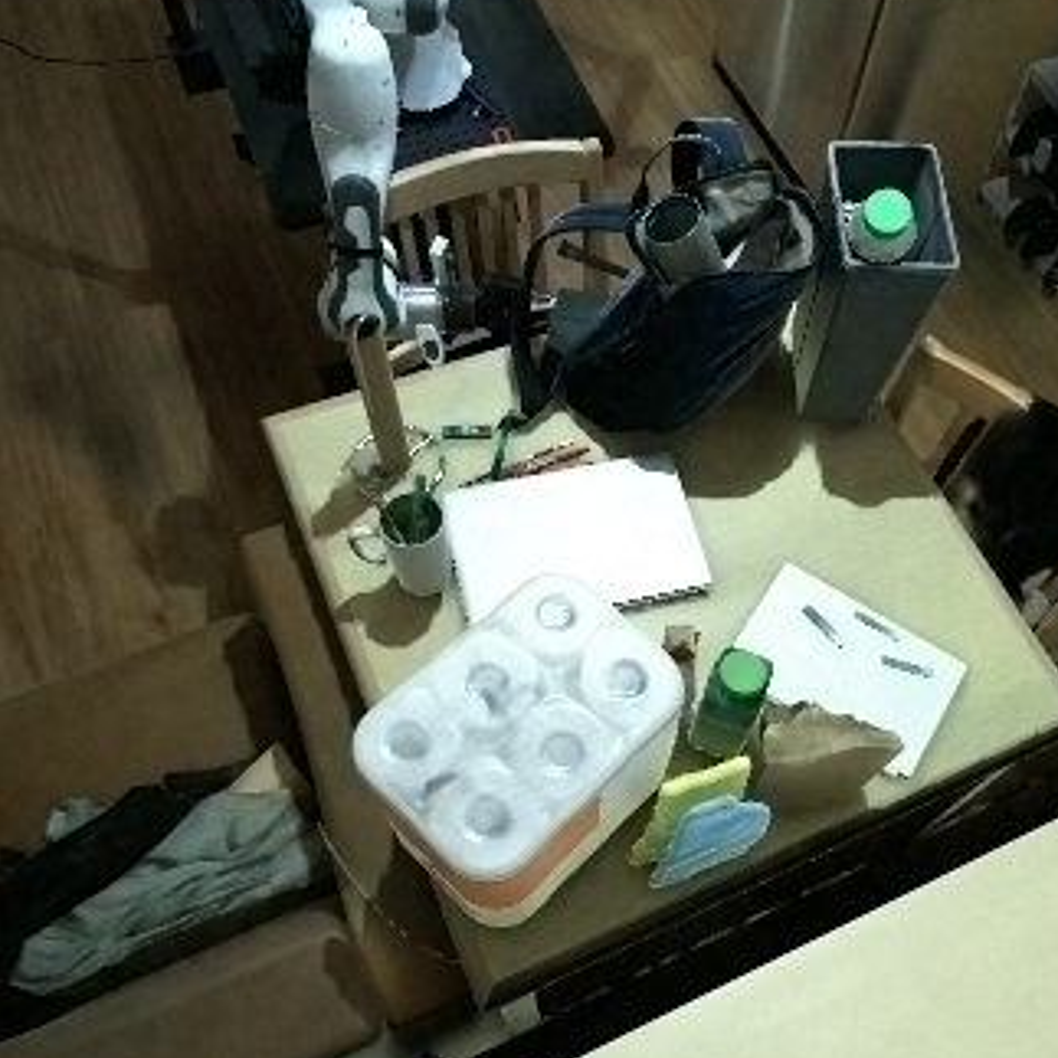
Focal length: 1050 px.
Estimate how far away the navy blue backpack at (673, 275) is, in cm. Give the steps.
True span ≈ 49.9 cm
Edge pixels: (527, 422), (775, 174)
Span in the image = √((775 − 527)² + (422 − 174)²) = 351 px
Distance = focal length × true span ÷ span in the image = 1050 × 49.9 ÷ 351 = 149.3 cm
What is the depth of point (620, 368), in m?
1.48
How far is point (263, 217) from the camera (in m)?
2.72
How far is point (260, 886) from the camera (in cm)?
145.8
